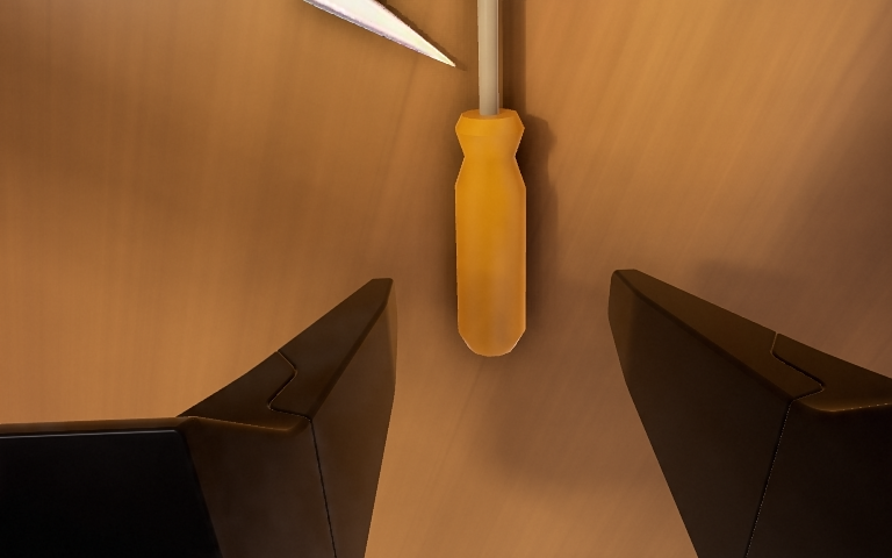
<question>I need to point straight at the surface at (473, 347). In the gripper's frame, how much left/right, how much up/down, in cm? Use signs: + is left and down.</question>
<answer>[0.4, 2.6]</answer>
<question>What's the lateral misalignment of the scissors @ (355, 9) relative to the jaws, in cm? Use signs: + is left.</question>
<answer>2.8</answer>
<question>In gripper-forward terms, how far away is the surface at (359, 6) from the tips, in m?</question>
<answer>0.032</answer>
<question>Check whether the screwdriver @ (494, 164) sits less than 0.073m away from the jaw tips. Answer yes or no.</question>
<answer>yes</answer>
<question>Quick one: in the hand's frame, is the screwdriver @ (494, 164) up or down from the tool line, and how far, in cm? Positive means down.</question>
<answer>-2.0</answer>
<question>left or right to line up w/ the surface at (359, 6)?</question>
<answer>left</answer>
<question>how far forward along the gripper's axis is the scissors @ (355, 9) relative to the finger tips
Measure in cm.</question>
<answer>3.2</answer>
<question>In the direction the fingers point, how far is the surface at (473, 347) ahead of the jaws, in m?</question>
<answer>0.022</answer>
